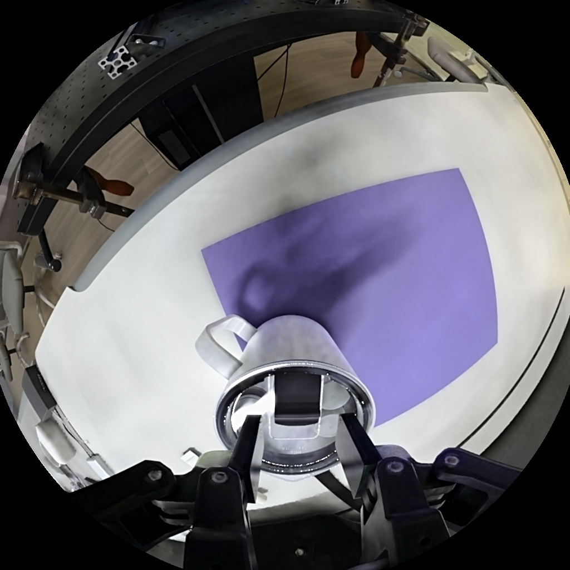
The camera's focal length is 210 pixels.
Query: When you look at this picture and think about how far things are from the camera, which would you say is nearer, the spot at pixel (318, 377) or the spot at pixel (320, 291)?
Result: Looks like the spot at pixel (318, 377).
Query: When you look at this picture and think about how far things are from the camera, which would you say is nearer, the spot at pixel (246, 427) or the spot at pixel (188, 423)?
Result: Looks like the spot at pixel (246, 427).
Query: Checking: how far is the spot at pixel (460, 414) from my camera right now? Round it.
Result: Looks like 20 centimetres.
